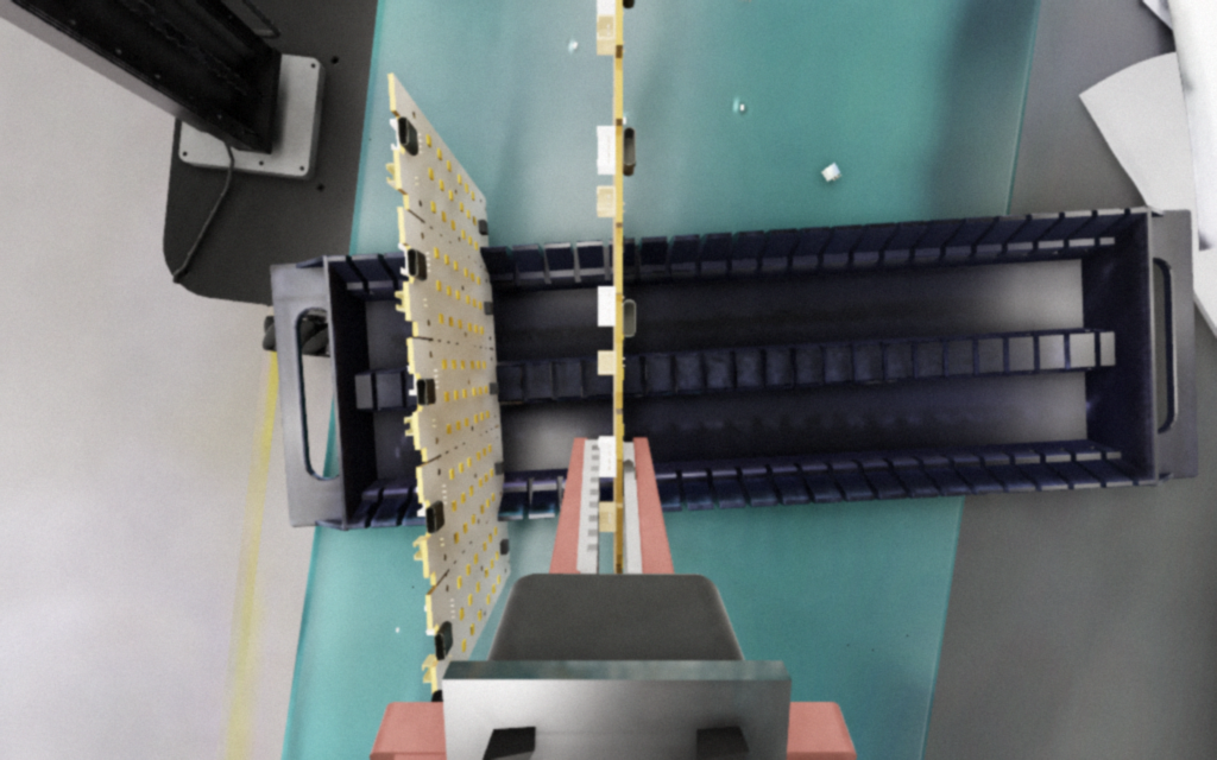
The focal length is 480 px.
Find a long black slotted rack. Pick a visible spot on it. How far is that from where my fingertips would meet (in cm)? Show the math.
Where the fingertips would meet: at (610, 466), depth ≈ 13.7 cm
Long black slotted rack: at (899, 393), depth ≈ 26.9 cm
Forward = object depth - fingertip depth = 26.9 - 13.7 = 13.2 cm
Right of the fingertips ≈ 16.2 cm
Down from the fingertips ≈ -1.7 cm
Distance = sqrt(forward^2 + right^2 + down^2) = sqrt(13.2^2 + 16.2^2 + (-1.7)^2) = 21.0 cm
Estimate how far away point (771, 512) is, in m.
0.275
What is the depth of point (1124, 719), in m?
0.283
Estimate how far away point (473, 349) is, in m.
0.217
